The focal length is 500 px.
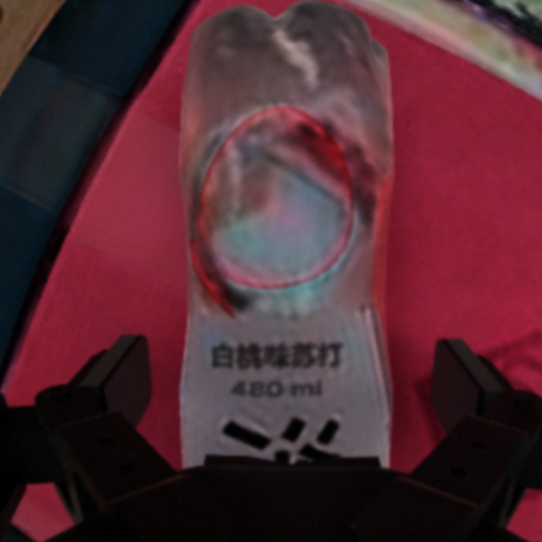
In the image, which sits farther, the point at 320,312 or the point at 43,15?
the point at 43,15

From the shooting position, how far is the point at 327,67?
0.12m

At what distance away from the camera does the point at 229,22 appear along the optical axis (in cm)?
12.0

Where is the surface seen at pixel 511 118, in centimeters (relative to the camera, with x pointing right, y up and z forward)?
(9.4, 6.0, 17.6)

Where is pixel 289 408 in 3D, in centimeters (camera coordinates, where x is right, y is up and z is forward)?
(0.4, -3.2, 11.6)

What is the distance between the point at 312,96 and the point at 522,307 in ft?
0.39

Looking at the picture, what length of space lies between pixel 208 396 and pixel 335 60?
90 millimetres

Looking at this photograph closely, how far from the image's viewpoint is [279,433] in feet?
0.38

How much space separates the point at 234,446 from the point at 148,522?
65 millimetres

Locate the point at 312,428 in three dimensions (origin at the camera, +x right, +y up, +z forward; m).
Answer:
(0.010, -0.038, 0.116)

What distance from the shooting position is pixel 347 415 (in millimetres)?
119

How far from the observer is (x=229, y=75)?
0.12 metres

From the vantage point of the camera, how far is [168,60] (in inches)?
7.14

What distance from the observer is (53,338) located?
0.18 meters

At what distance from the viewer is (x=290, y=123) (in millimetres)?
116

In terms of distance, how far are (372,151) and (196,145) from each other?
0.04 meters

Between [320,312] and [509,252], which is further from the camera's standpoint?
[509,252]

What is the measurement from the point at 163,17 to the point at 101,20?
27 millimetres

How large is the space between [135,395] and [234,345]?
0.111 ft

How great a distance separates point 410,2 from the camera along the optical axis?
0.18m
